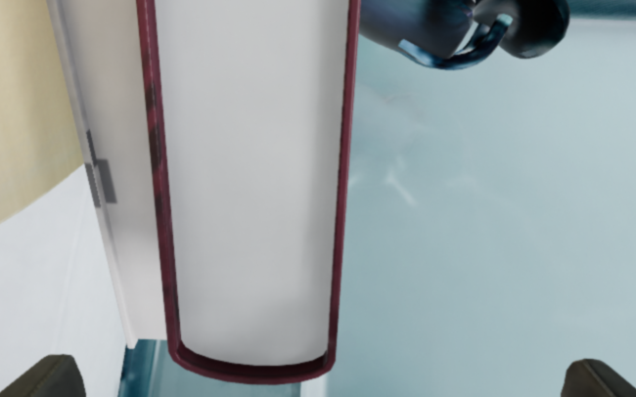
Ranking the point at (329,2) and the point at (280,265) by depth, the farther comes out as the point at (280,265).
Ranking the point at (610,384) and the point at (282,210) by depth, the farther comes out as the point at (282,210).
The 3D distance between the dark red hardcover book at (246,216) and the point at (179,27) comes to 0.04 metres.
The camera sees the dark red hardcover book at (246,216) at a depth of 0.12 metres.
Taking depth into account, the point at (329,2) and the point at (610,384) are 0.08 metres apart.
Taking depth into account, the point at (282,210) and the point at (159,160) are 0.03 metres apart.
